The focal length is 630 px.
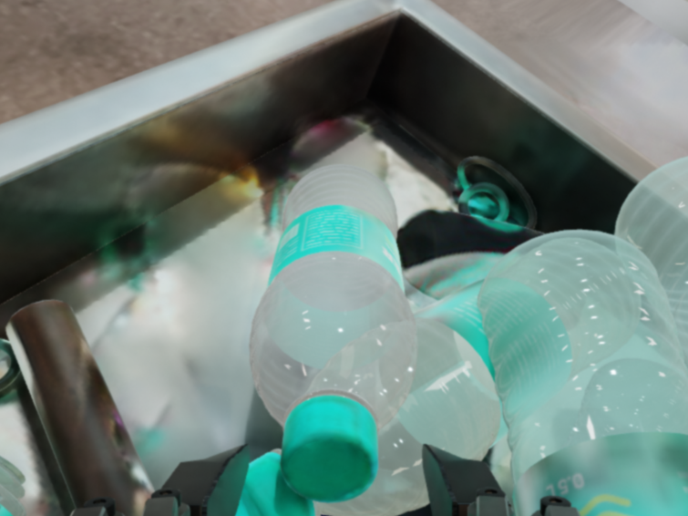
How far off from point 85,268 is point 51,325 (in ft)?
0.20

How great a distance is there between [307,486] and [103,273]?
0.20m

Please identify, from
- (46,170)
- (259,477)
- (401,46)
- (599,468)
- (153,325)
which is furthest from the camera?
(401,46)

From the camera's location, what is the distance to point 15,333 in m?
0.28

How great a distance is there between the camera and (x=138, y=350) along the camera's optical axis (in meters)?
0.32

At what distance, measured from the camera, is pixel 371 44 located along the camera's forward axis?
44.3cm

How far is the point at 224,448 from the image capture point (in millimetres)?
301

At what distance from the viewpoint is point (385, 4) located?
437 mm

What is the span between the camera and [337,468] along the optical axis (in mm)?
192

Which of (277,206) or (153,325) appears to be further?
(277,206)

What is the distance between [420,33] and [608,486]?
0.35 m

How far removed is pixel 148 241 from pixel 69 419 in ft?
0.41

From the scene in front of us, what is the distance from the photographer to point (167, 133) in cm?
32.3

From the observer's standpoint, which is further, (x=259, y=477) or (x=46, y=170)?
(x=46, y=170)

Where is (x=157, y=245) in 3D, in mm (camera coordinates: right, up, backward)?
(-107, 7, -359)

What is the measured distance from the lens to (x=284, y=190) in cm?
41.5

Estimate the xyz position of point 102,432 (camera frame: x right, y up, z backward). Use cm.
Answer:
(-10.0, -7.2, -26.0)
